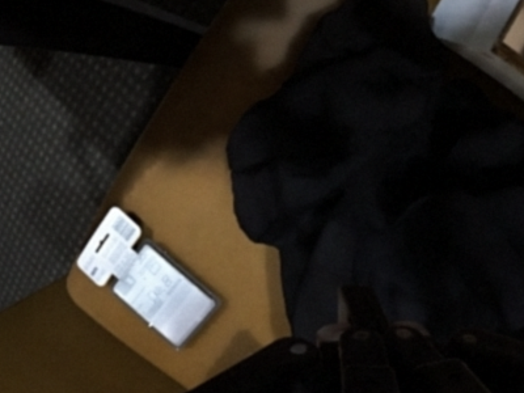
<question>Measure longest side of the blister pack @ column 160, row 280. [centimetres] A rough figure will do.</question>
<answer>17 centimeters</answer>
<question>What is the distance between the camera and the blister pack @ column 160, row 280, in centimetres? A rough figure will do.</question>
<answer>52 centimeters</answer>
